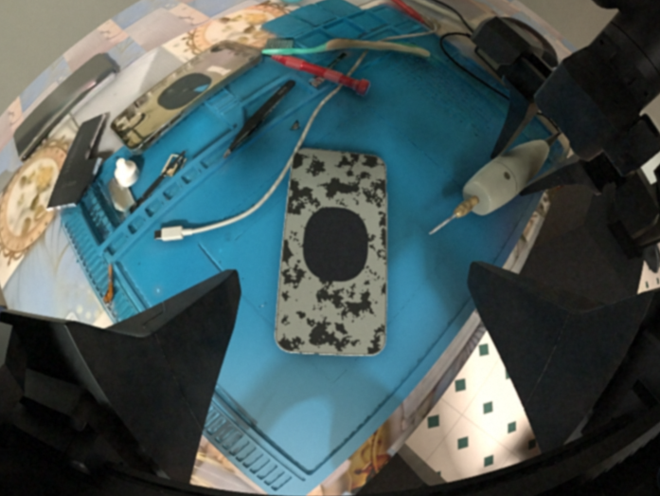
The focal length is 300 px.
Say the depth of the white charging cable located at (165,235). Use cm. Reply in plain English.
The scene depth at the white charging cable located at (165,235) is 19.2 cm.
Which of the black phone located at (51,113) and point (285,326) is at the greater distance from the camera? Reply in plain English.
Of the black phone located at (51,113) and point (285,326), the more remote from the camera is the black phone located at (51,113).
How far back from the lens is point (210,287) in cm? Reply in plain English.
Relative to the camera, point (210,287) sits at a depth of 8.5 cm.
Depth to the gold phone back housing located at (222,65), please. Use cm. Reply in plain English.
Along the camera's viewing axis, the gold phone back housing located at (222,65) is 24.2 cm out.
